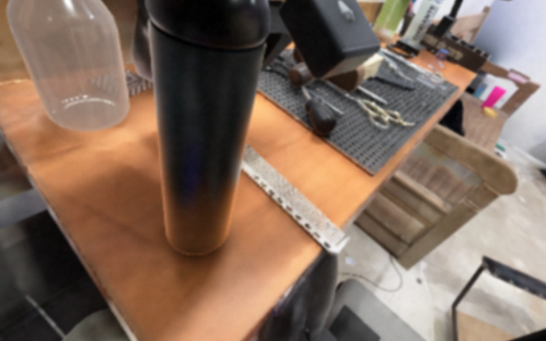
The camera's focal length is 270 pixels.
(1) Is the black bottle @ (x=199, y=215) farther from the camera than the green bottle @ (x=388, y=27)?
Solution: no
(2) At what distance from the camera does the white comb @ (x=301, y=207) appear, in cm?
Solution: Maybe 22.0 centimetres.
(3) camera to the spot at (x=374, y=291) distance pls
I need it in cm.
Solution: Depth: 123.9 centimetres.
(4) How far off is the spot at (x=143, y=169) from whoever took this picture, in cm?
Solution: About 21.8 centimetres.
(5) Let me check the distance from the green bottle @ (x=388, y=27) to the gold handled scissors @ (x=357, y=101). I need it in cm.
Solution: Close to 37.7 centimetres.
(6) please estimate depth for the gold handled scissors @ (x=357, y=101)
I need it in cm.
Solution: Maybe 36.2 centimetres.
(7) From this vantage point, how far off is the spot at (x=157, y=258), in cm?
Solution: It's 17.4 centimetres away.
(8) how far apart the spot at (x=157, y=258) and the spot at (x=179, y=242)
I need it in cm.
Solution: It's about 2.1 centimetres.
